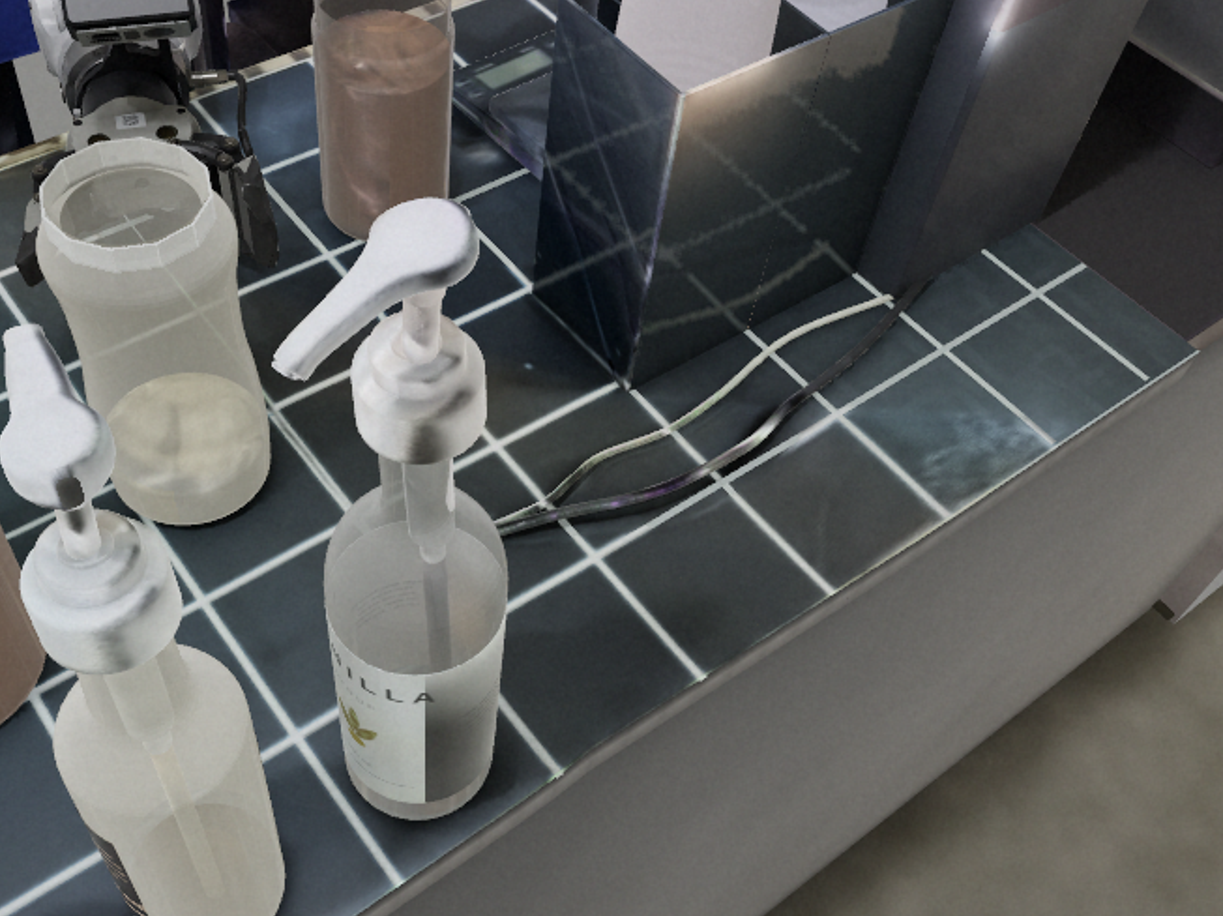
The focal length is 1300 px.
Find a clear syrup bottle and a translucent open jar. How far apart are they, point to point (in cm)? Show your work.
Clear syrup bottle: at (452, 581), depth ≈ 49.4 cm
Translucent open jar: at (208, 433), depth ≈ 68.4 cm
Offset across the image ≈ 15.7 cm
Depth offset = 68.4 - 49.4 = 19.0 cm
Distance = √(offset across the image² + depth offset²) = √(15.7² + 19.0²) = 24.6 cm
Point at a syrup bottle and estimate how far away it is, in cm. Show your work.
Pixel: (188, 725)
Edge pixels: (92, 836), (263, 772)
Apparent size = √((263 - 92)² + (836 - 772)²) = 183 px
Actual size ≈ 6.8 cm
Distance = focal length · actual size / apparent size = 1300 · 6.8 / 183 = 48.3 cm
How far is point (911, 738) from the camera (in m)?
1.39
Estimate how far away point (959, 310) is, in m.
0.90
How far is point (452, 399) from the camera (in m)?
0.42
